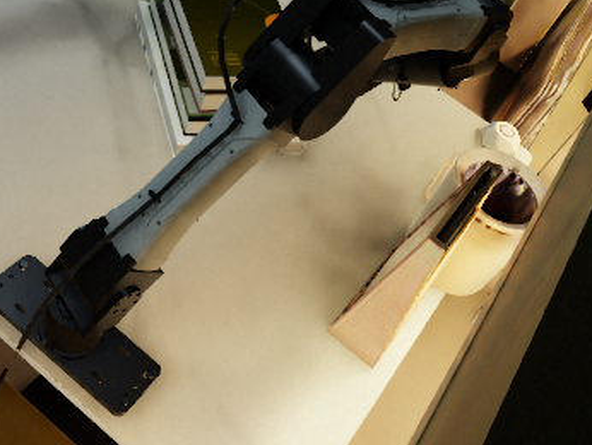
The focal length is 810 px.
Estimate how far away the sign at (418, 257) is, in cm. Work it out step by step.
Physical size ≈ 27.9 cm
Edges: (349, 350), (491, 161)
Apparent size = √((491 - 349)² + (350 - 161)²) = 236 px
Distance = focal length · physical size / apparent size = 810 · 27.9 / 236 = 95.8 cm
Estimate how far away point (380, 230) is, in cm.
111.5
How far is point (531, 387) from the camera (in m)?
0.489
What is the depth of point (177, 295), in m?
0.947
